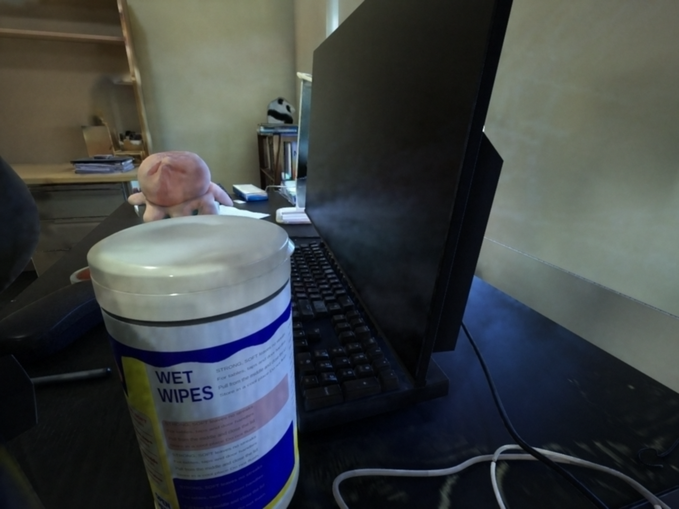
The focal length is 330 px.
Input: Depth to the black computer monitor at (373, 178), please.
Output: Somewhere near 13 inches.
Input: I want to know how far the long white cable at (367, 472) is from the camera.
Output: Approximately 10 inches.
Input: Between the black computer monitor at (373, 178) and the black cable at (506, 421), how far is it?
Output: Best guess: 9 inches.
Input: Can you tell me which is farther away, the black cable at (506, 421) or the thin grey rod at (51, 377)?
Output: Probably the thin grey rod.
